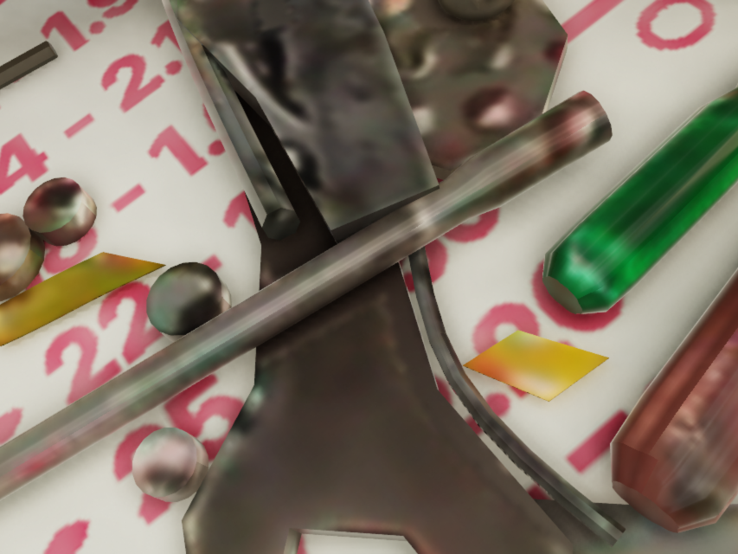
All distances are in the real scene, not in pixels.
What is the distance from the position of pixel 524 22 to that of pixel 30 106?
5.42 inches

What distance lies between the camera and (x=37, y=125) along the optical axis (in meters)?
0.206

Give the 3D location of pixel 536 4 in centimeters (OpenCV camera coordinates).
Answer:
(4.1, -6.7, 18.2)

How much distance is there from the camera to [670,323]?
14.6cm

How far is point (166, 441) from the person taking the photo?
150 mm

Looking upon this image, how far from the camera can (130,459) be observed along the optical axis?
6.19 inches

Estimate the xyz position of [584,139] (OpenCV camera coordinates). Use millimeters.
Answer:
(43, -27, 148)

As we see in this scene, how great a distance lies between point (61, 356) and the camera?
0.172 meters

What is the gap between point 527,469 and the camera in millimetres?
132

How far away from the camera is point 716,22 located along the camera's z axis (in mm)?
176

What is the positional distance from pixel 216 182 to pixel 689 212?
0.357 feet

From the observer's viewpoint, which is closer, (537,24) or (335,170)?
(335,170)

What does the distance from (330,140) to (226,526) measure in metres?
0.081

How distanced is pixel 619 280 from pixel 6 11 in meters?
0.200

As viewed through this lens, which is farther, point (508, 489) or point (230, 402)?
point (230, 402)

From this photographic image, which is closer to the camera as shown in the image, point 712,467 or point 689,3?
point 712,467

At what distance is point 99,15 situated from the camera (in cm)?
22.0
